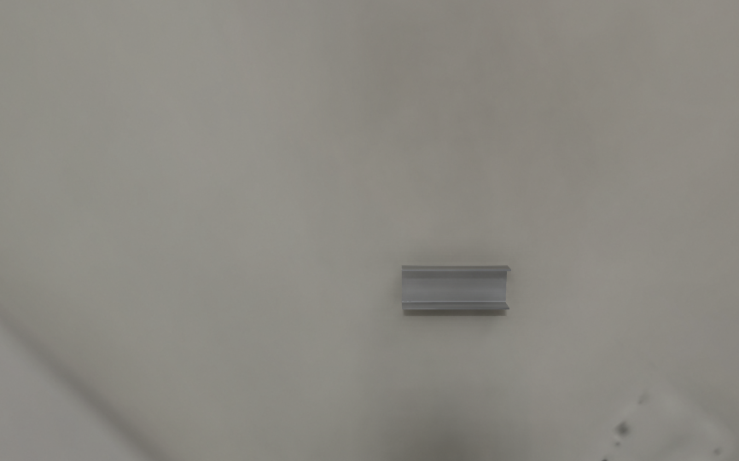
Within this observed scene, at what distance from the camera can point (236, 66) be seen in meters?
0.166

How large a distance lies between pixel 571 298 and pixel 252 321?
0.101 meters

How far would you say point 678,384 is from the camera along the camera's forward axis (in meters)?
0.179

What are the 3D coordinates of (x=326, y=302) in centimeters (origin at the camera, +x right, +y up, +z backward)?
(-1.4, -2.3, -17.8)

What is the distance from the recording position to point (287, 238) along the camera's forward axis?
175 millimetres

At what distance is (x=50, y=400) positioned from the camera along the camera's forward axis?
0.187 m

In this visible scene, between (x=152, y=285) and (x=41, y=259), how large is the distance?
0.114 feet

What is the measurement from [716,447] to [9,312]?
23.4cm

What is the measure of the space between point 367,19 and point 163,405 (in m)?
0.137

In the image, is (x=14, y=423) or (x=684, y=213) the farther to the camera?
(x=14, y=423)

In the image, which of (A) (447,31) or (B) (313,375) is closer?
(A) (447,31)

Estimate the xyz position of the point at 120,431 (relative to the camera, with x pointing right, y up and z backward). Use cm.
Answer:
(-8.2, -6.7, -18.9)

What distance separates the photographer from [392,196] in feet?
0.563

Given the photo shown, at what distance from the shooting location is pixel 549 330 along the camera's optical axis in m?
0.177

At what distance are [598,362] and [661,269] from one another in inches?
1.40

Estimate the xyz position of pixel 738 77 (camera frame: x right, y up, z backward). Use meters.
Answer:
(0.107, 0.045, -0.162)

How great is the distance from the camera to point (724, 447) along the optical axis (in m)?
0.182

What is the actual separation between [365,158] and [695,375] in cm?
12.7

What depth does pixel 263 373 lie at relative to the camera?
0.183 meters

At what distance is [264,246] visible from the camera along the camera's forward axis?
0.176 meters
